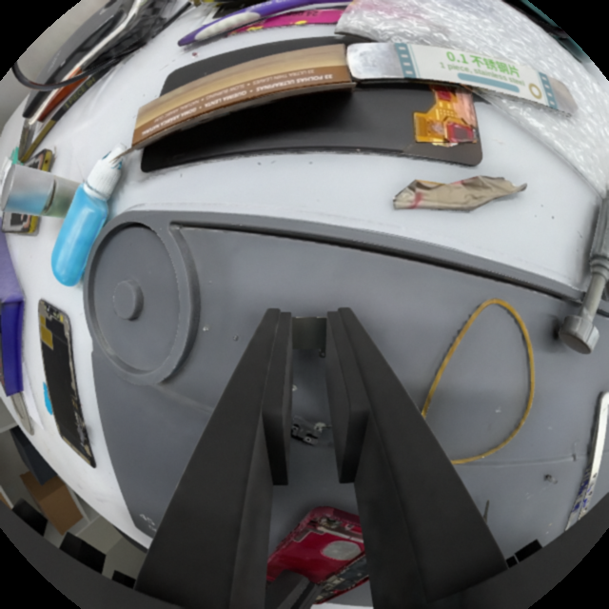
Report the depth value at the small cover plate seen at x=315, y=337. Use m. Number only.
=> 0.076
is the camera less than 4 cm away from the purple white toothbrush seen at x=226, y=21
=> no
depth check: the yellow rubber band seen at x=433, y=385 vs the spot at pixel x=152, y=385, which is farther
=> spot at pixel x=152, y=385
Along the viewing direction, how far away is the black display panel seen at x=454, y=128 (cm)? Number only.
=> 7.2
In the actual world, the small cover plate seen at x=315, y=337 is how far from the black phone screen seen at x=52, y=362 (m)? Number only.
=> 0.223
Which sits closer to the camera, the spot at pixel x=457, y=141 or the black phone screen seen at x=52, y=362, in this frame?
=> spot at pixel x=457, y=141
